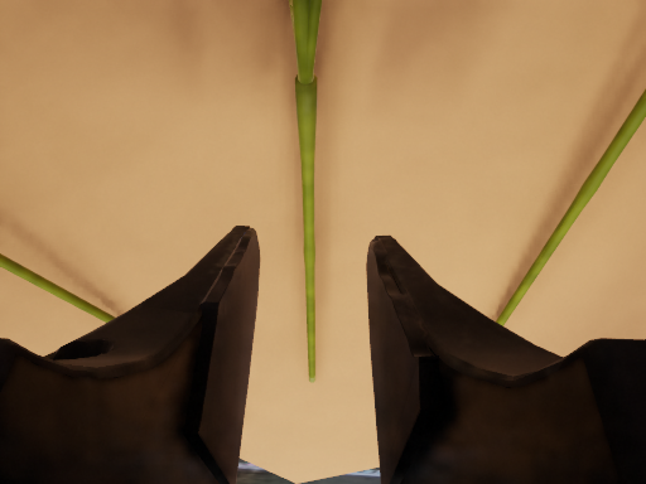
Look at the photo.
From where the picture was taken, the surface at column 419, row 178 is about 20.8 centimetres away.
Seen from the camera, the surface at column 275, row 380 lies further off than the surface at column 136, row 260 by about 10.6 centimetres.
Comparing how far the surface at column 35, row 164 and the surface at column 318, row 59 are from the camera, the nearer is the surface at column 318, row 59.
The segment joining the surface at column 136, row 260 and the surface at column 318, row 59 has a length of 12.5 centimetres.
